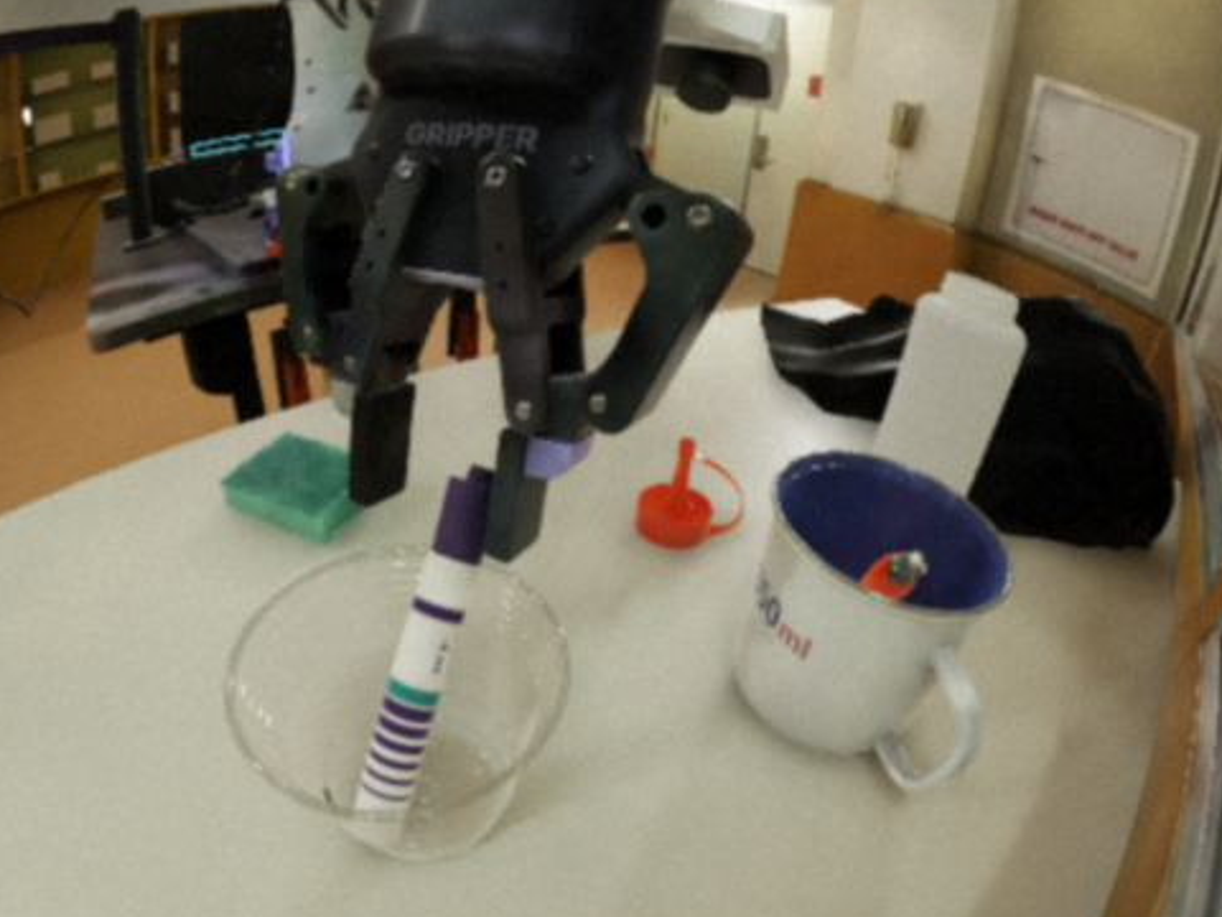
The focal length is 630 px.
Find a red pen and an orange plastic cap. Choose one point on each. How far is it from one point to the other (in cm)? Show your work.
Red pen: pixel (894, 576), depth ≈ 16.6 cm
Orange plastic cap: pixel (681, 510), depth ≈ 32.8 cm
Offset in the image plane ≈ 4.8 cm
Depth offset = 32.8 - 16.6 = 16.2 cm
Straight-line distance = √(offset in the image plane² + depth offset²) = √(4.8² + 16.2²) = 16.9 cm
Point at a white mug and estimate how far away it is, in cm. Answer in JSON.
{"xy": [831, 526], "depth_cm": 26.2}
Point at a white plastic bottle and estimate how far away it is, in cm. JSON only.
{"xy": [976, 357], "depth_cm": 21.2}
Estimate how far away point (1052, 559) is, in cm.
35.3
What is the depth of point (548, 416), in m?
0.149
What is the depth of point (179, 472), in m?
0.349
